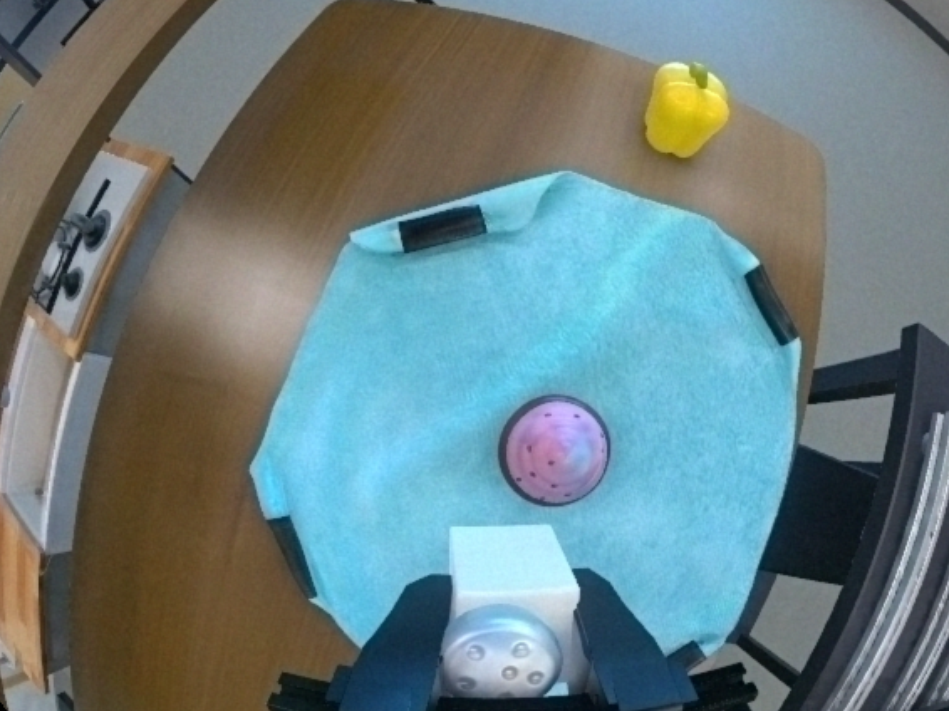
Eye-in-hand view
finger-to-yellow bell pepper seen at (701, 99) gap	9.9 in
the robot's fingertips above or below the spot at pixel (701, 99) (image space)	below
